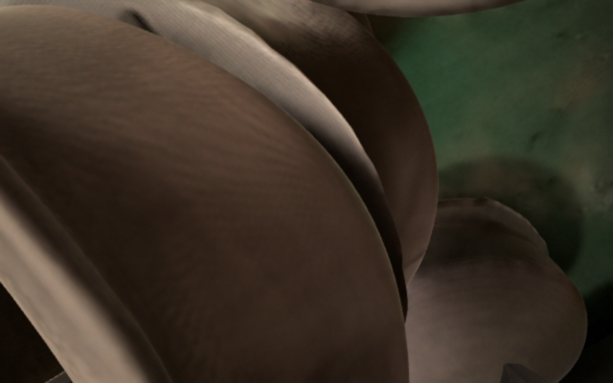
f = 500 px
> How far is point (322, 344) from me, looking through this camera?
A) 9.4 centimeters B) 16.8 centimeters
A
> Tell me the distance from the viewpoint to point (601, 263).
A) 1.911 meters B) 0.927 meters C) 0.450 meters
C
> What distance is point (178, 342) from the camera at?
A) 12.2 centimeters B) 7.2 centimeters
B
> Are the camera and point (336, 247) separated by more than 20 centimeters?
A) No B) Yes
A
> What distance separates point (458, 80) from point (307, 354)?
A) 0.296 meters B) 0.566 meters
A
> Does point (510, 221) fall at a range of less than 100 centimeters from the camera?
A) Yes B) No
A
